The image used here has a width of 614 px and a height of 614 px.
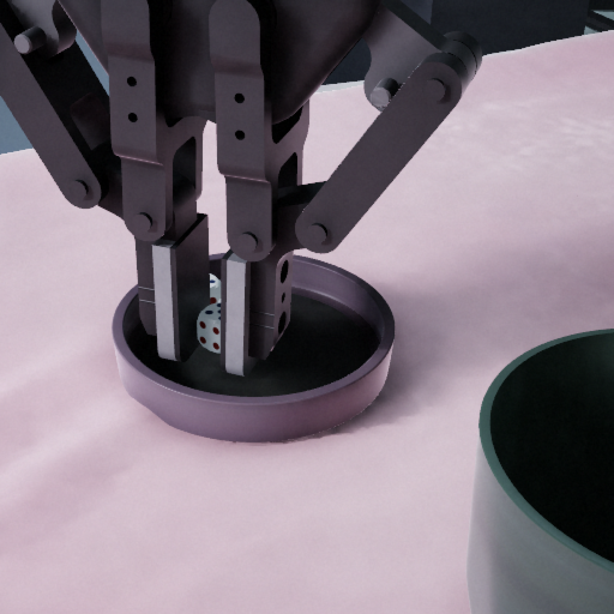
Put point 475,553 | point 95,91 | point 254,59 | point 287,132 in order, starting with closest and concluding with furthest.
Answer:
point 475,553, point 254,59, point 287,132, point 95,91

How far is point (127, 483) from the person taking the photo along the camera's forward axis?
0.945 ft

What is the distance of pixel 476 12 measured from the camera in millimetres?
699

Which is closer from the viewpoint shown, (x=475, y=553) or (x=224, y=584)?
(x=475, y=553)

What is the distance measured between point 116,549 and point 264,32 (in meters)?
0.13

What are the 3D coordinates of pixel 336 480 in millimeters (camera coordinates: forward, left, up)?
(292, -8, -45)

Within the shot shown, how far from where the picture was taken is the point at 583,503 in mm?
246

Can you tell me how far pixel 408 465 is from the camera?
298mm

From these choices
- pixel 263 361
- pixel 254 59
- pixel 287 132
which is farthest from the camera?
pixel 263 361

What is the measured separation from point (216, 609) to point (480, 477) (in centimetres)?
8.3

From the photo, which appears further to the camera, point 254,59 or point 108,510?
point 108,510

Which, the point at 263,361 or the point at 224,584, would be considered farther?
the point at 263,361

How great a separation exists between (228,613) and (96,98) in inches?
5.43

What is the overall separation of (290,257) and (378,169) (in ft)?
0.16

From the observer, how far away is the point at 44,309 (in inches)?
14.07

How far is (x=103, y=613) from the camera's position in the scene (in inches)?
9.84

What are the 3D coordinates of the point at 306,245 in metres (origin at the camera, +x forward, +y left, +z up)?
(0.274, 0.000, 0.015)

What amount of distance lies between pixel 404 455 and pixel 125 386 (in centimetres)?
8.2

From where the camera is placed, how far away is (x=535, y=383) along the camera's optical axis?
0.732 ft

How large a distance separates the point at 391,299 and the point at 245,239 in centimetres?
10.1

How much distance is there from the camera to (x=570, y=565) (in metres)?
0.17

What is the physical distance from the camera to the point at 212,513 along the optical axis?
27.8cm

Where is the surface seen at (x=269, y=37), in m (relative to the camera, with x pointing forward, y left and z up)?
(0.249, 0.008, 0.060)
